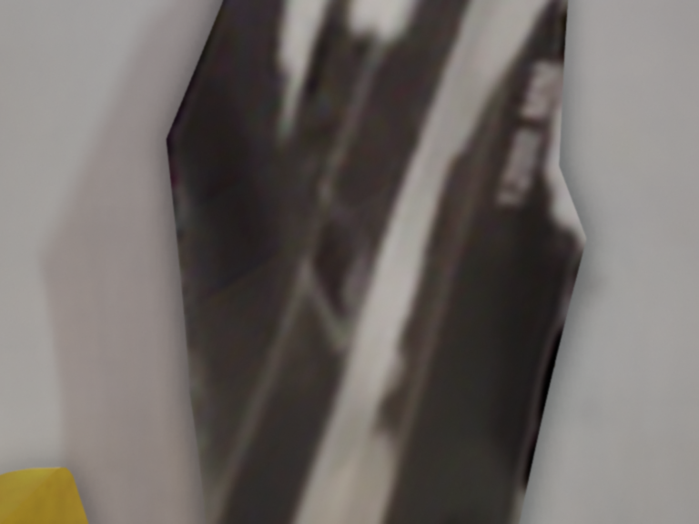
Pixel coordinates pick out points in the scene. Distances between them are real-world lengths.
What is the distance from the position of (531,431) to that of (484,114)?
4.0cm

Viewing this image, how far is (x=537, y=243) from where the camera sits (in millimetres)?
107

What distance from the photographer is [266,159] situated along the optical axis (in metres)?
0.10

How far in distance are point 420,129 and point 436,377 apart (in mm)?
31

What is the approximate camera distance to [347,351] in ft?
0.35

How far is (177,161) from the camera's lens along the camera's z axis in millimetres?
103

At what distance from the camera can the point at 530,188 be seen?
10.8 centimetres

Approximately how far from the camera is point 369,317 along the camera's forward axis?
0.355 feet

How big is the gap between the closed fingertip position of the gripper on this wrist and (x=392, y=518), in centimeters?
0.8

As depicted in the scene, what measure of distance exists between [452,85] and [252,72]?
1.00 inches

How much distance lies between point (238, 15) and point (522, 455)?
63 millimetres

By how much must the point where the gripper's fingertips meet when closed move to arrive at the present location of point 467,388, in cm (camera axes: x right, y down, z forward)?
(0.9, -1.0, 1.1)

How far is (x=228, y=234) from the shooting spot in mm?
105

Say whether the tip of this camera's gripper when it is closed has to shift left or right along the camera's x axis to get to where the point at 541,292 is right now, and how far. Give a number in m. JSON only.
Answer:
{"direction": "right", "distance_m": 0.018}

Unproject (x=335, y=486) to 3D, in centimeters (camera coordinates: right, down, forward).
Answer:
(-0.2, 2.7, 10.3)

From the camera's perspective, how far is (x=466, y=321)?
0.11 m

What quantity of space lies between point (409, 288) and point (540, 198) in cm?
2.0

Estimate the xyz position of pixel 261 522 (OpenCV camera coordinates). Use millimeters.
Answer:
(-10, 30, 100)

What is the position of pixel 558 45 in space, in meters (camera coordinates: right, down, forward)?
(0.027, -0.028, 0.112)

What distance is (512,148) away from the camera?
109 millimetres
